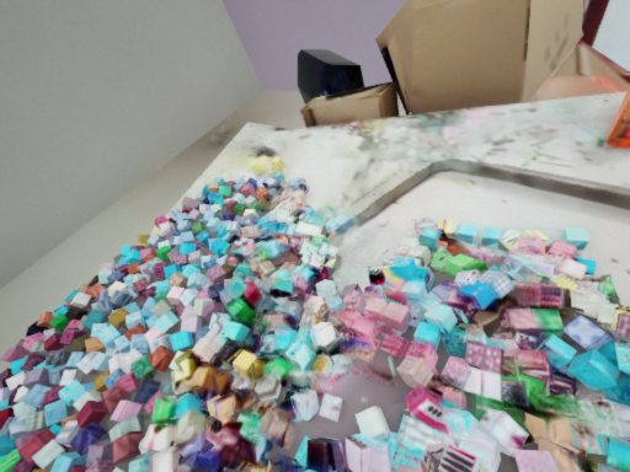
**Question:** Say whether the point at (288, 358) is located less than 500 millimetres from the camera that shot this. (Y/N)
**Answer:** Y

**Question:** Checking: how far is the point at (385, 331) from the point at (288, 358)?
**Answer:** about 116 millimetres

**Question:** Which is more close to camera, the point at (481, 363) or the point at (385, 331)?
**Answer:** the point at (481, 363)

